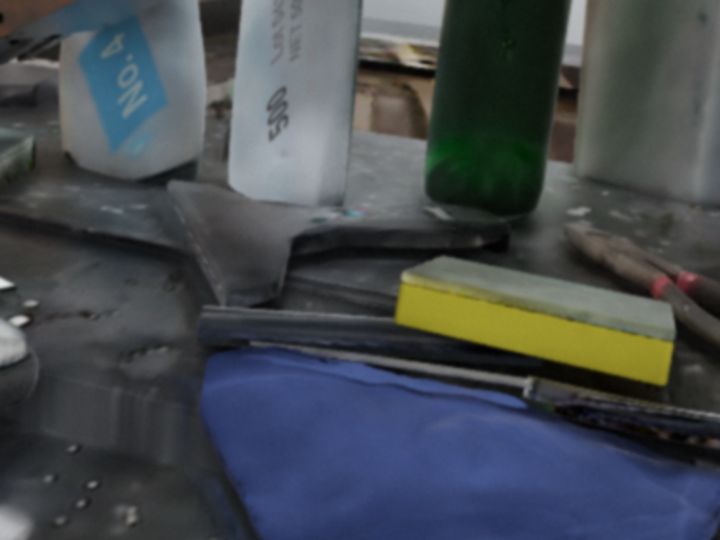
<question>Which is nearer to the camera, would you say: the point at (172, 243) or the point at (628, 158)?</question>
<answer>The point at (172, 243).</answer>
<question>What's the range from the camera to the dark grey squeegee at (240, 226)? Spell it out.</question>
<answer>Four hundred forty-six millimetres.</answer>
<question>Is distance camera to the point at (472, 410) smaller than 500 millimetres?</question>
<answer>Yep.</answer>
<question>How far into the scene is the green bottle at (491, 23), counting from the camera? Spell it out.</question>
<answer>Four hundred ninety-three millimetres.</answer>
